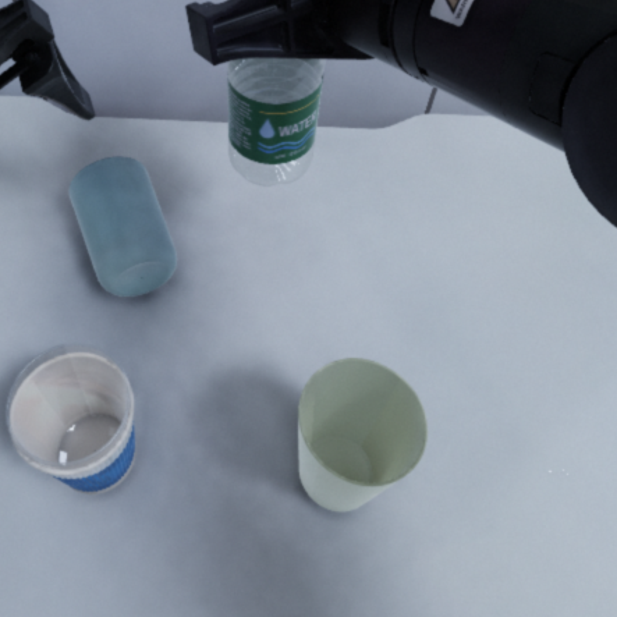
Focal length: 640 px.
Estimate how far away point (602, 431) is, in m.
0.47
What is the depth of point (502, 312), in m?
0.53
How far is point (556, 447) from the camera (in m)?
0.46
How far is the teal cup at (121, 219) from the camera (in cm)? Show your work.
Physical span ≈ 11.7 cm
Endpoints: (101, 160), (146, 292)
Span in pixels = sqrt((146 - 101)^2 + (292 - 160)^2) = 139 px
Distance = focal length * physical span / span in pixels = 640 * 11.7 / 139 = 53.9 cm
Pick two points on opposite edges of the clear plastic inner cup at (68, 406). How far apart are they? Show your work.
Physical span ≈ 7.7 cm
Endpoints: (68, 342), (68, 469)
Span in pixels = 469 - 342 = 127 px
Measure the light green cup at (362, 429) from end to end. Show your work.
Physical span ≈ 8.8 cm
Endpoints: (362, 357), (362, 504)
Span in pixels = 504 - 357 = 147 px
